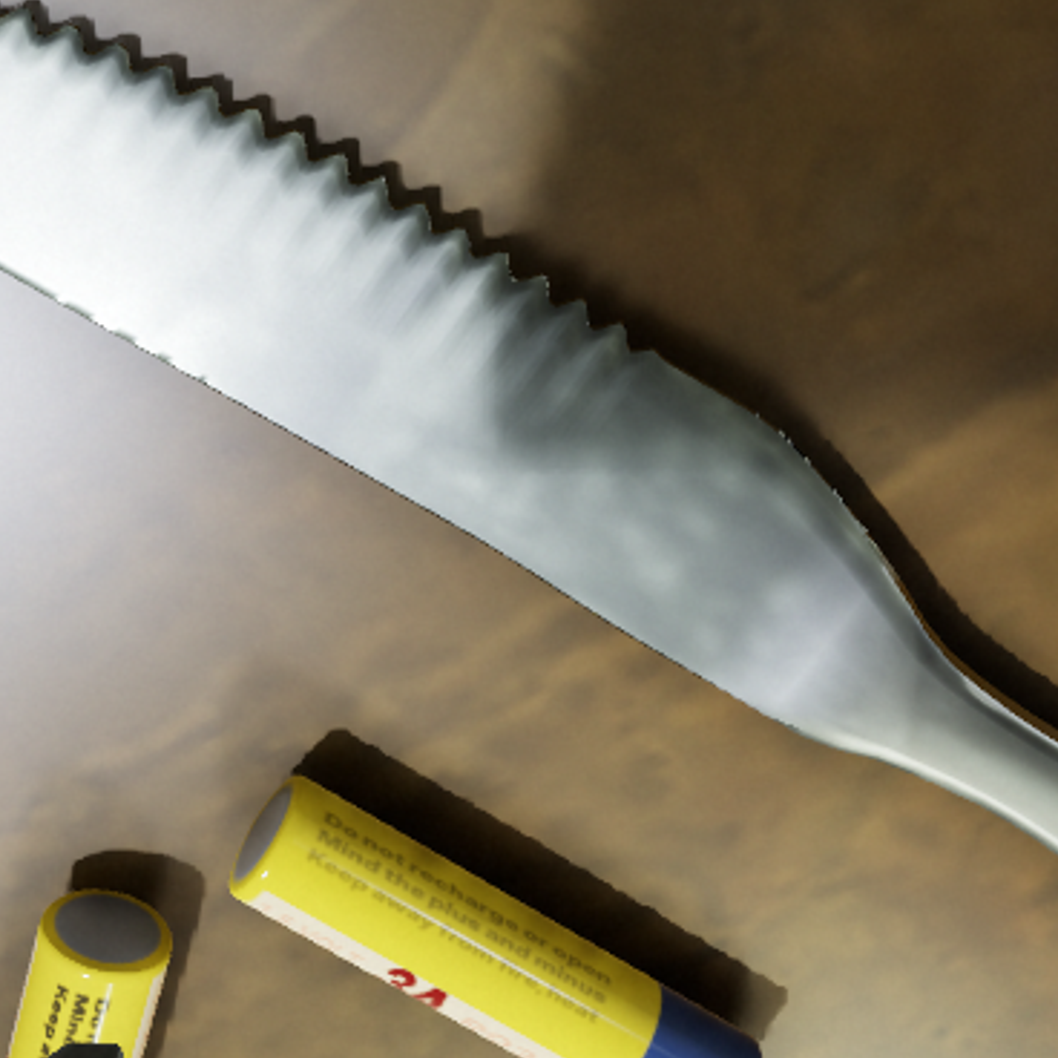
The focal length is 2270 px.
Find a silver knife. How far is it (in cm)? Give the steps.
Location: (602, 470)
Opposite edges: (577, 603), (709, 385)
Size in the image = √((709 − 577)² + (603 − 385)²) = 255 px
Actual size ≈ 1.9 cm
Distance from the camera = focal length × actual size ÷ size in the image = 2270 × 1.9 ÷ 255 = 16.9 cm
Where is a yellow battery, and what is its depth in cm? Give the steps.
Location: (415, 947)
Opposite edges: (466, 1026), (534, 908)
Size in the image = √((534 − 466)² + (1026 − 908)²) = 136 px
Actual size ≈ 1.0 cm
Distance from the camera = focal length × actual size ÷ size in the image = 2270 × 1.0 ÷ 136 = 16.7 cm
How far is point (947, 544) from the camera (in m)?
0.164
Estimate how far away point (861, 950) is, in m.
0.179
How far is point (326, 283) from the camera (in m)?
0.153
